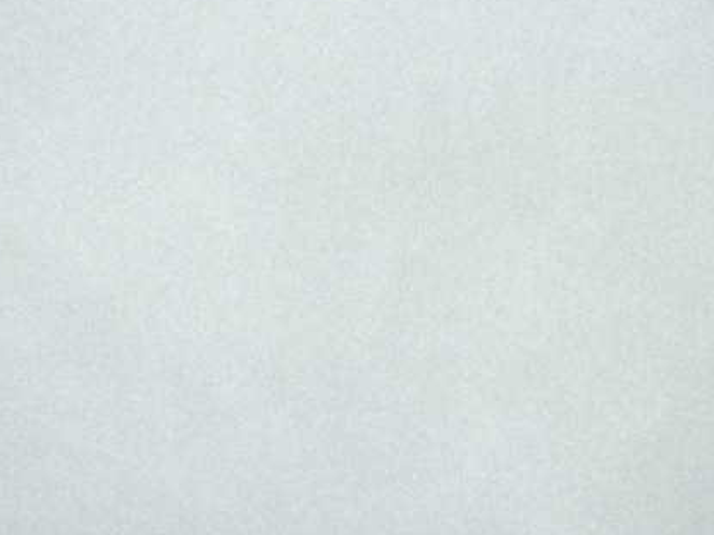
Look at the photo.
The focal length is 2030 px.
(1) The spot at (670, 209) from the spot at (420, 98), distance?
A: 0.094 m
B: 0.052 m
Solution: B
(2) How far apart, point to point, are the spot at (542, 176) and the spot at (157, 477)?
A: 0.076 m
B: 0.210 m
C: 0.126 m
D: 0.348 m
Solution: C
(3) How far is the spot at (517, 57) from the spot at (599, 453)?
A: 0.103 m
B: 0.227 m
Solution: A
